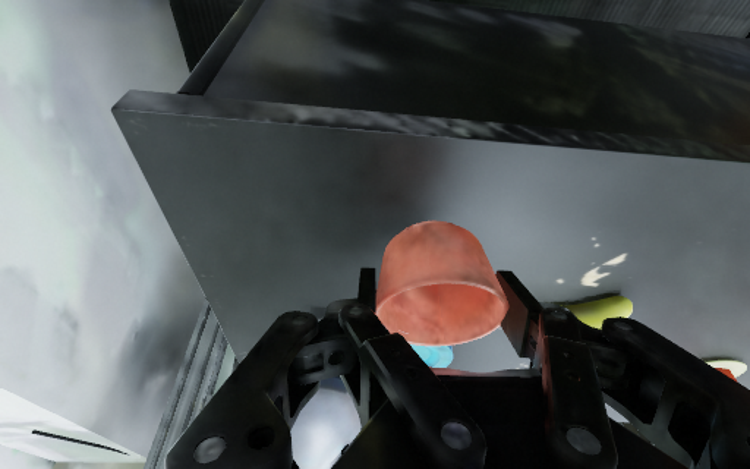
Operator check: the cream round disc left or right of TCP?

right

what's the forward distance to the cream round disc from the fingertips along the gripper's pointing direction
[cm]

16.1

